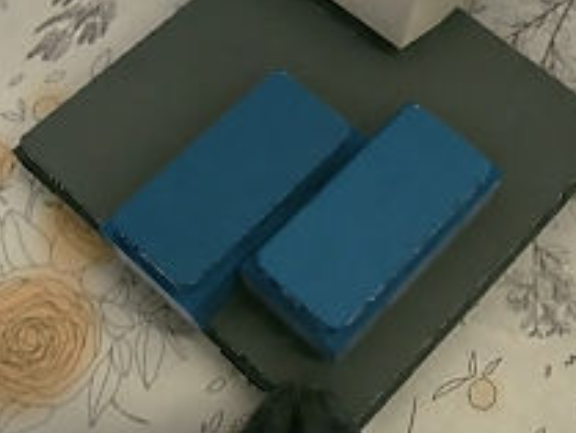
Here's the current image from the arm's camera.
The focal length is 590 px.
**how much farther is pixel column 213, row 393 compared to pixel column 332, row 348**
around 2.5 cm

**Could you figure out which of the blue toy brick near column 191, row 246 and pixel column 456, row 9 is farther away?**
pixel column 456, row 9

**Judging from the image, how far is the blue toy brick near column 191, row 246 from pixel column 332, row 348?**
around 4.1 cm

